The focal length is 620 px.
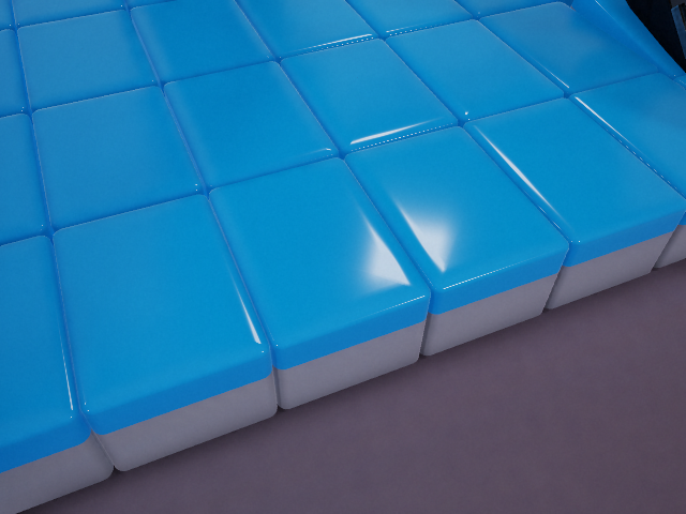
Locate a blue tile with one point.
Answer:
[114, 131]

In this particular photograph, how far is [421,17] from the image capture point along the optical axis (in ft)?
0.699

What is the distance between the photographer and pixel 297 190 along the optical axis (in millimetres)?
152

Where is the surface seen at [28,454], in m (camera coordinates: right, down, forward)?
(-0.057, 0.036, 0.112)

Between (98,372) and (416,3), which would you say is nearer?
(98,372)

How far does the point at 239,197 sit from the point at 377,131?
0.045 m

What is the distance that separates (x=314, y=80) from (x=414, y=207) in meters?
0.061

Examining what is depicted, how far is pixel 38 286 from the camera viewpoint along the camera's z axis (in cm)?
13.0

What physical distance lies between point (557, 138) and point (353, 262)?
73mm

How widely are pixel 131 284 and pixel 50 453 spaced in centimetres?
3.6

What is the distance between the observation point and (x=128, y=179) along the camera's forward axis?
15.3 centimetres

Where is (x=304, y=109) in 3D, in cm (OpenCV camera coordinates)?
(-1.1, -4.2, 17.5)

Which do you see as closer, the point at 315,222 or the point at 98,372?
the point at 98,372

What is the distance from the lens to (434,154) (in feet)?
0.532

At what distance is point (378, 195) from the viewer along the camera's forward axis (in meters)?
0.151

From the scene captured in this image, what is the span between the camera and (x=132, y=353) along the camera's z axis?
11.9 cm

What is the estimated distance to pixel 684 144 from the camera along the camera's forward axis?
6.59 inches

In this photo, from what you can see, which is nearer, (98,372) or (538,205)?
(98,372)
